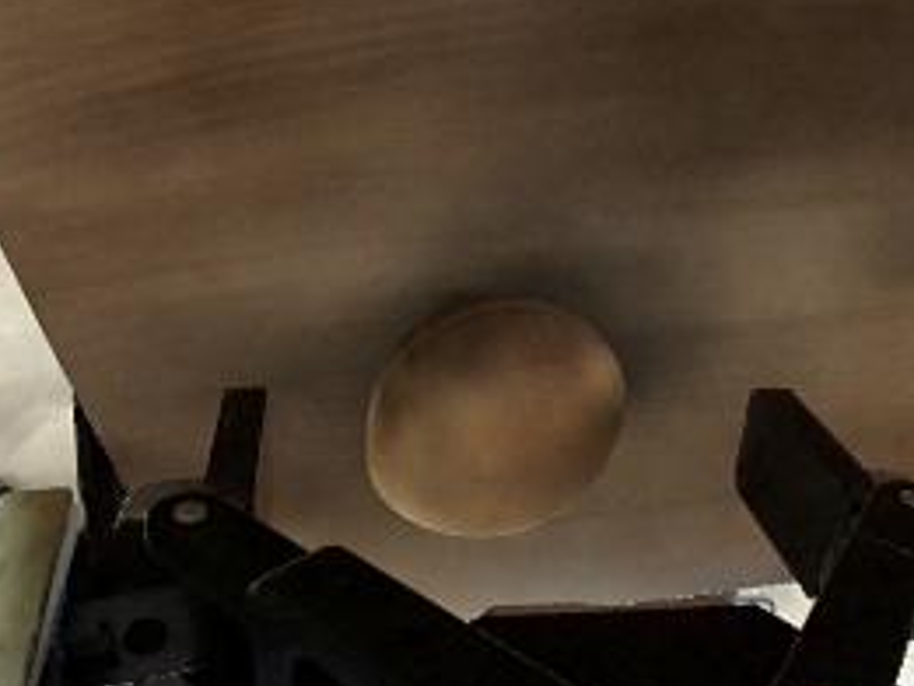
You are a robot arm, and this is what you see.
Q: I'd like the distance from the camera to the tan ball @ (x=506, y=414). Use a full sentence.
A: The distance from the camera to the tan ball @ (x=506, y=414) is 6.2 inches.
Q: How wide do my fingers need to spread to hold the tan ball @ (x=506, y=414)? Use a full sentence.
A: To fit around the tan ball @ (x=506, y=414), the fingers should spread 1.9 inches.
